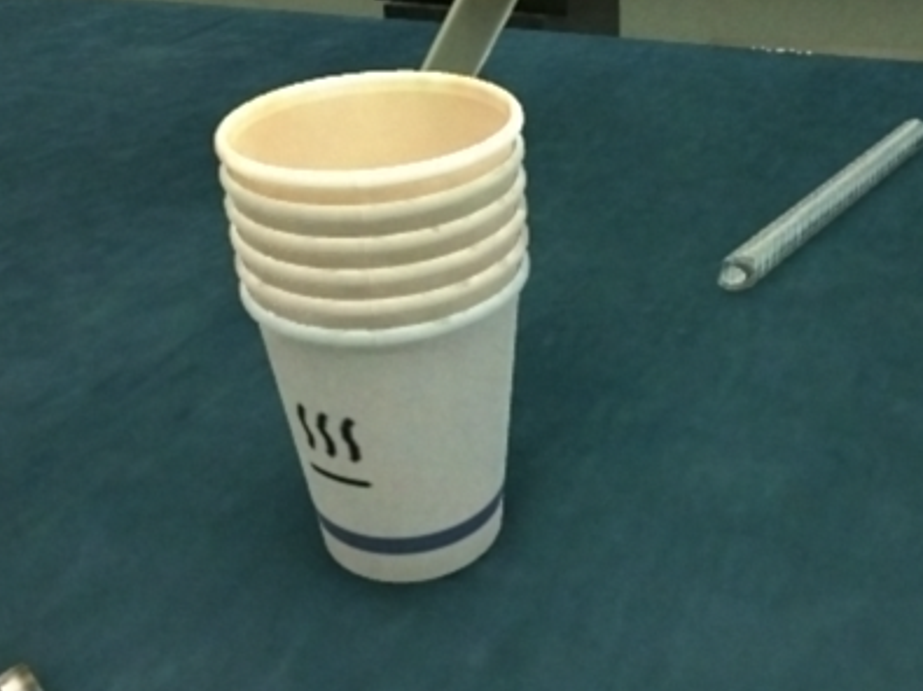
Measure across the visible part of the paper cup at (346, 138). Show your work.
Physical size ≈ 7.2 cm
Opposite edges: (215, 138), (515, 138)
Size in pixels = 515 − 215 = 300 px
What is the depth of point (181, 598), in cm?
31.6
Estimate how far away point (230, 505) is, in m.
0.352
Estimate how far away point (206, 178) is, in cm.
59.3
